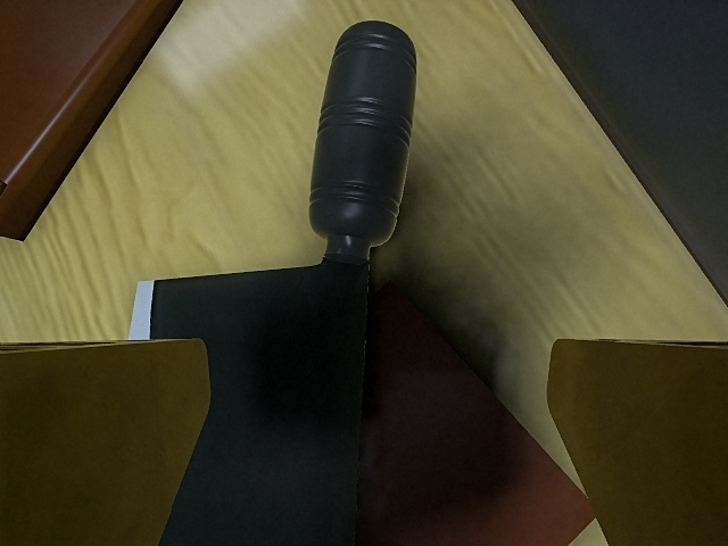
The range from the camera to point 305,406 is 17.2 centimetres.
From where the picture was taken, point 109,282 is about 20.9 centimetres away.
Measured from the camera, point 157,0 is 21.5 centimetres away.
